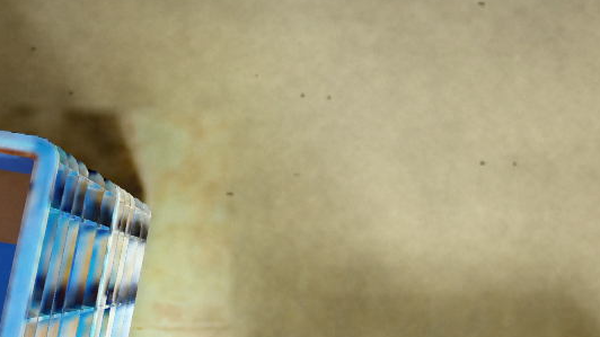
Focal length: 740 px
The point at column 80, row 271 vs the point at column 324, row 45, which is nearer the lens?
the point at column 80, row 271

Tell me if the point at column 142, row 182 is nearer to the camera than 3 feet. Write 1 for yes and 0 for no.
0

distance from camera to the point at column 578, row 334, in feet?
about 4.3 feet

What's the range from the camera to the point at column 241, row 200, in feet?
about 4.3 feet

The point at column 484, row 335 is how far from the camera, in feet?
about 4.2 feet

i need the depth for the point at column 174, row 162
(in feet)
about 4.3 feet

